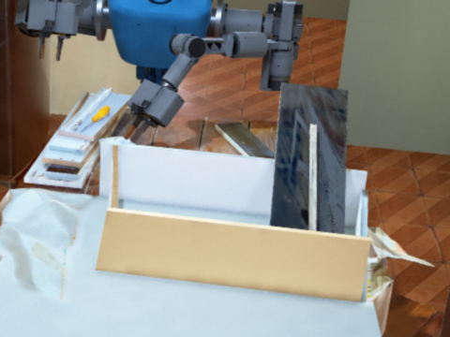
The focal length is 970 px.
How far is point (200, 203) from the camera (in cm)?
236.7
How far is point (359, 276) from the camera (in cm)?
198.6
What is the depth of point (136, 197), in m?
2.386
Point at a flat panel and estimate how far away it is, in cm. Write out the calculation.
Location: (300, 193)
Opposite edges: (275, 155), (345, 161)
Size in pixels = √((345 − 275)² + (161 − 155)²) = 70 px
Real size ≈ 16.3 cm
Distance from the camera = focal length × real size / size in pixels = 970 × 16.3 / 70 = 225.9 cm
